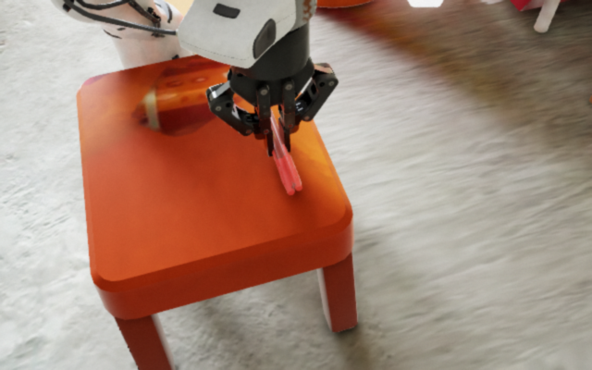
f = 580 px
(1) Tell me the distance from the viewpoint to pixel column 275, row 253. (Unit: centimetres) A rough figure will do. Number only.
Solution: 59
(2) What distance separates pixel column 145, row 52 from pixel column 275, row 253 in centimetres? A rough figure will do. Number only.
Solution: 40
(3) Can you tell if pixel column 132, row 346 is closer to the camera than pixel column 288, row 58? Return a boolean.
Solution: False
